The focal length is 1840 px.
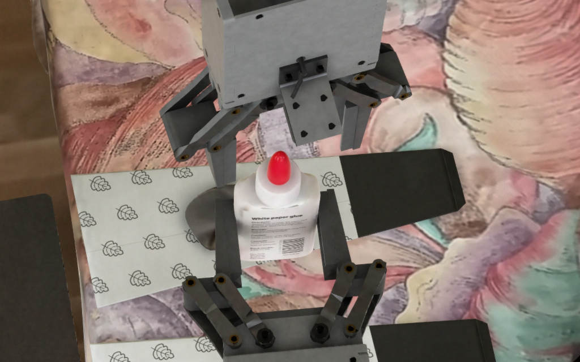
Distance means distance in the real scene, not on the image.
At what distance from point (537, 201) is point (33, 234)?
560 mm

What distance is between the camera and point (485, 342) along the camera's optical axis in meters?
1.377

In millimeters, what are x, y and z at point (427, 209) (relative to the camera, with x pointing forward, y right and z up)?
(1423, 106, -22)

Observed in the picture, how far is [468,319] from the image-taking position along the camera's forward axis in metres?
1.384

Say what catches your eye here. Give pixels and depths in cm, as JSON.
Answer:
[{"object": "white glue bottle", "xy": [268, 213], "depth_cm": 118.1}]

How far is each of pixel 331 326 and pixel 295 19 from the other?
0.269 meters

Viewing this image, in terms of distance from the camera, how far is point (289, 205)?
46.14 inches

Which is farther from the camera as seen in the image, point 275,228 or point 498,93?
point 498,93

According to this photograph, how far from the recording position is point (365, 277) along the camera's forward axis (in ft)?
3.857

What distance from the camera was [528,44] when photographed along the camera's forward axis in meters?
1.494

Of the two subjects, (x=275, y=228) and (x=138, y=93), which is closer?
(x=275, y=228)

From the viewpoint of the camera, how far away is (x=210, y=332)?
1180 millimetres

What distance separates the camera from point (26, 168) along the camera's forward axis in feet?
7.451

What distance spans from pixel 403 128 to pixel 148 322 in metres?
0.257

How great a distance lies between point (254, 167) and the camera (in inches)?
56.57

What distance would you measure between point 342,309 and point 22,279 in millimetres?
634

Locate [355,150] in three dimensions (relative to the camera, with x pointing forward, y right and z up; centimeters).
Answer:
(144.7, 5.1, 2.4)

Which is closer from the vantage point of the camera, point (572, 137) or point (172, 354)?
point (172, 354)
